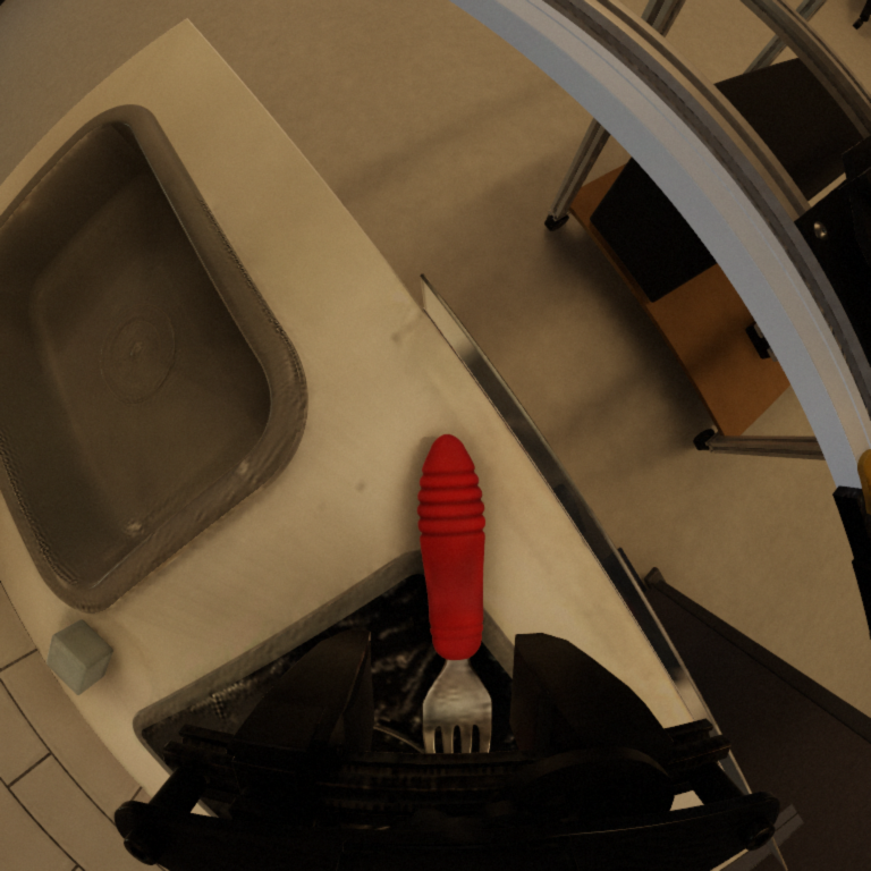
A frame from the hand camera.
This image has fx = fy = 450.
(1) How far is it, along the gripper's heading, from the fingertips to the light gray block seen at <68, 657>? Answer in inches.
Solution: approximately 1.6 inches
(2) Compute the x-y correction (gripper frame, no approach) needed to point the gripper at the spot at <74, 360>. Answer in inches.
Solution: left 9.5 inches, up 4.5 inches
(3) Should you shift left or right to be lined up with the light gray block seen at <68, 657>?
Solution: left
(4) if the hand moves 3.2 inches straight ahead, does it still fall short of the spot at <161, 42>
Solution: no
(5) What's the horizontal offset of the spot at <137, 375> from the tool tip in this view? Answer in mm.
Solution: left 182 millimeters
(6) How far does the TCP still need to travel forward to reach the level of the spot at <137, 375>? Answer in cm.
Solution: approximately 12.6 centimeters
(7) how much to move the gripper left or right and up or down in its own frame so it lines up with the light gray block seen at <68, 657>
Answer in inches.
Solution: left 6.7 inches, down 1.6 inches
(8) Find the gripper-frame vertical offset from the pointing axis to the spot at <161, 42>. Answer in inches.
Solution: up 11.9 inches
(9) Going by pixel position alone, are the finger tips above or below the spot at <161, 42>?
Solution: below
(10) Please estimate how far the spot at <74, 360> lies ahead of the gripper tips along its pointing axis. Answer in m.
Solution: approximately 0.126 meters
